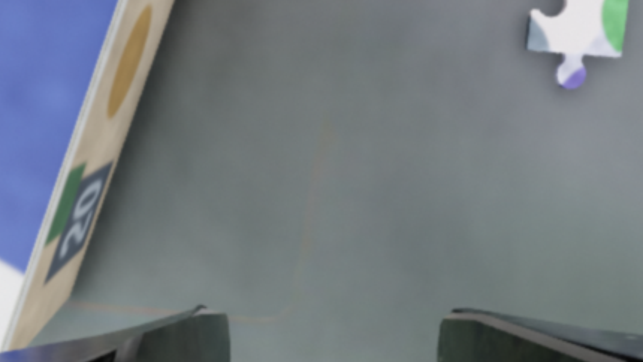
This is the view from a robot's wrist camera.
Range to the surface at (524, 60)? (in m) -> About 0.190 m from the camera.
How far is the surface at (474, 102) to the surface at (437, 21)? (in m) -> My estimate is 0.028 m.
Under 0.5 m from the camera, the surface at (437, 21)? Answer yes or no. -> yes
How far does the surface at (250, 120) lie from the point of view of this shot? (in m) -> Estimated at 0.185 m.
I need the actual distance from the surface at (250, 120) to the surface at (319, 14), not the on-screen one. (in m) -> About 0.038 m apart.
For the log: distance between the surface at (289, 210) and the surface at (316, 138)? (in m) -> It's about 0.024 m.
